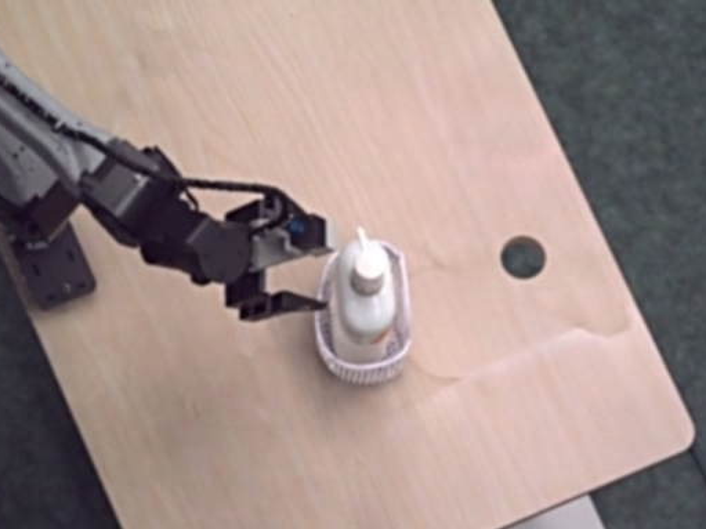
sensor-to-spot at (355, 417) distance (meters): 4.11
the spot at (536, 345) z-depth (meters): 4.15
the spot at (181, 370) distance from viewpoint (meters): 4.12
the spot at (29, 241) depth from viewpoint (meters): 4.11
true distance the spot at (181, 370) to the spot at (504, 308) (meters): 0.35
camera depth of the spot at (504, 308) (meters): 4.16
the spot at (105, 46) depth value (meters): 4.22
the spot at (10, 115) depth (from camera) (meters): 3.75
